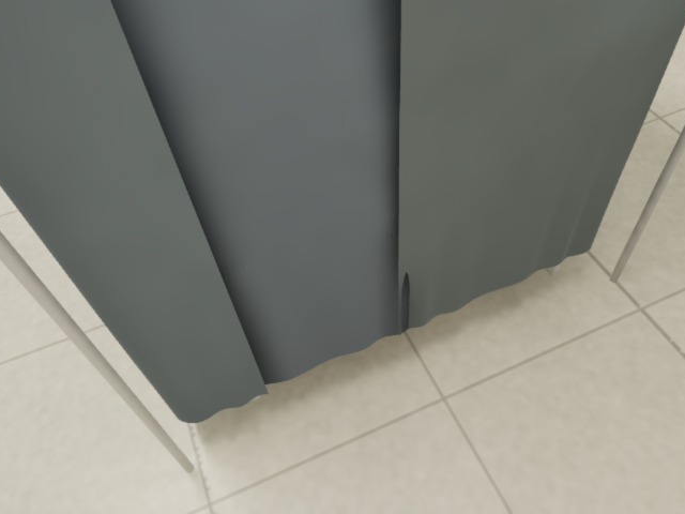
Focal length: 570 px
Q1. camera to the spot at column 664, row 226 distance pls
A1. Approximately 1.69 meters.

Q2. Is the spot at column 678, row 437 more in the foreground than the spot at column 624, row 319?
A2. Yes.

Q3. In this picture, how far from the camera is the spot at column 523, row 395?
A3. Approximately 1.40 meters.

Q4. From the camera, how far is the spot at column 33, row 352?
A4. Approximately 1.58 meters.

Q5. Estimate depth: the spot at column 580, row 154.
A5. Approximately 1.15 meters.

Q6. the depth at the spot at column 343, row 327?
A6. Approximately 1.25 meters.

